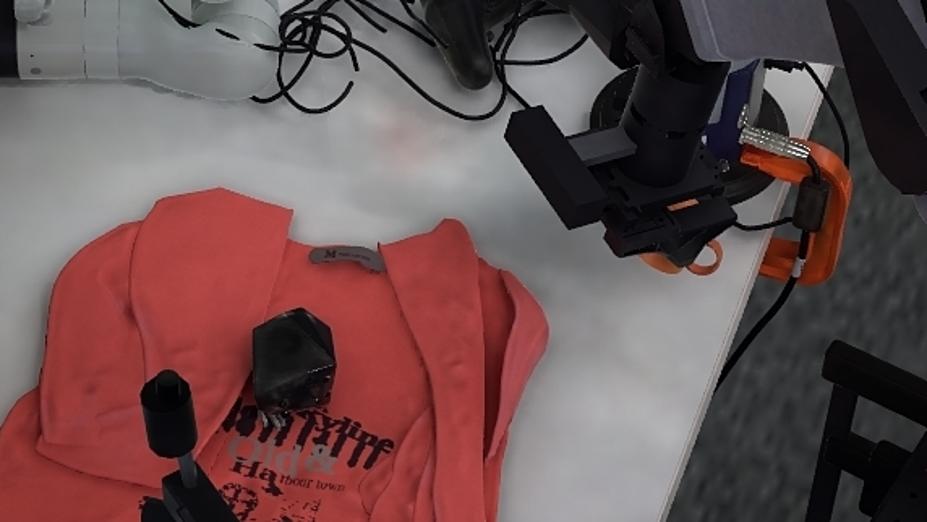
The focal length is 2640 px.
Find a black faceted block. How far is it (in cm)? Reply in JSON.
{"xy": [284, 376], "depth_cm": 186.2}
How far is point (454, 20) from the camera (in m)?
2.12
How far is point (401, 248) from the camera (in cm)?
199.5
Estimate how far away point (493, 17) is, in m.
2.14
